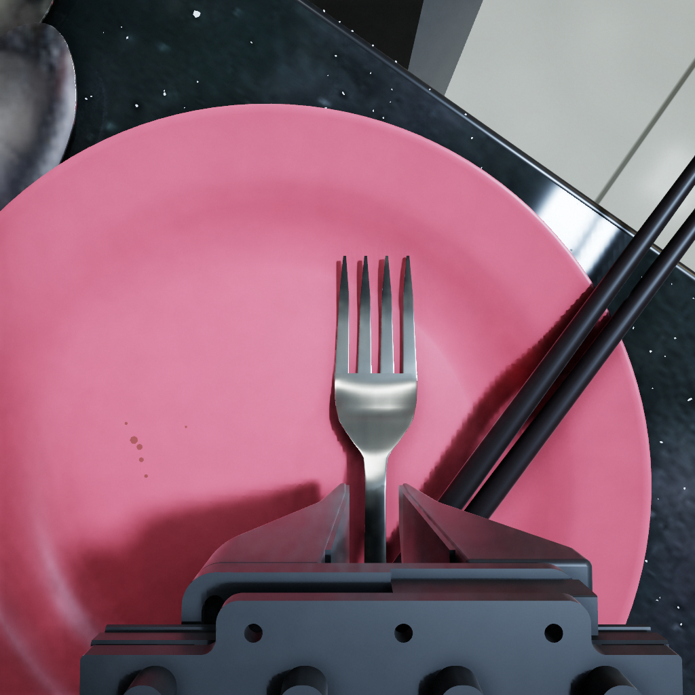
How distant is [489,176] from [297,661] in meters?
0.140

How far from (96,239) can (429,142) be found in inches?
3.99

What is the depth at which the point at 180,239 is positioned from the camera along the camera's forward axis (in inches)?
7.87

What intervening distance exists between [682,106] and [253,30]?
1.067 metres

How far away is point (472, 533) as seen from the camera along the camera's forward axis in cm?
12.2

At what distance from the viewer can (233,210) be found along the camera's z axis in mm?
197

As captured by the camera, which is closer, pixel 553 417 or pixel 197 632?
pixel 197 632

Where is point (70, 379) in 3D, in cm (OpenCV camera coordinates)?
(-8.7, 1.0, 20.5)

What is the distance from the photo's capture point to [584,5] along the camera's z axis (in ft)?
3.456

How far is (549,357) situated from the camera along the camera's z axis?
182 mm

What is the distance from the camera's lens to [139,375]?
0.674ft

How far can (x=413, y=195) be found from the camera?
189 mm

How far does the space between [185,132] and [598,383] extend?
13.9 centimetres

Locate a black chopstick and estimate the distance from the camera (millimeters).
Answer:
(471, 469), 187 millimeters

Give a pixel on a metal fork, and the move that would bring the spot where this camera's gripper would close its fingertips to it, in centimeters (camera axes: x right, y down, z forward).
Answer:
(381,403), offset (0.3, -2.7, 1.8)

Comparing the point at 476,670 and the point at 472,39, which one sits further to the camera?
the point at 472,39

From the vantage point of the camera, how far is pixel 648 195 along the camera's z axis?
1.061m

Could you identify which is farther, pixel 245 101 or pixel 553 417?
pixel 245 101

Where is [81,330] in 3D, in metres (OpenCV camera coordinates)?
(-0.083, -0.005, 0.203)
